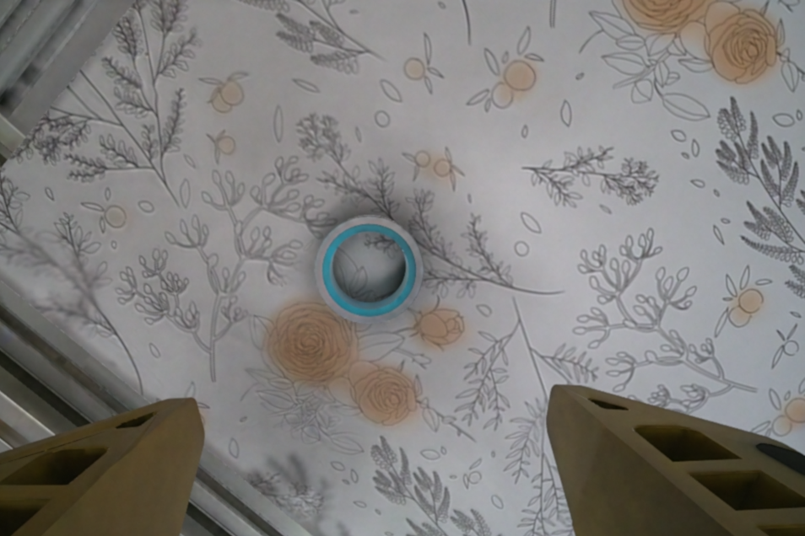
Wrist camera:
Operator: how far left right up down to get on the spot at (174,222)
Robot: Left 8.2 centimetres; up 1.0 centimetres
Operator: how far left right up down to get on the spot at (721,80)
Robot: Right 14.1 centimetres; up 6.3 centimetres
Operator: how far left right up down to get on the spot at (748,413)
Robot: Right 17.0 centimetres; down 7.1 centimetres
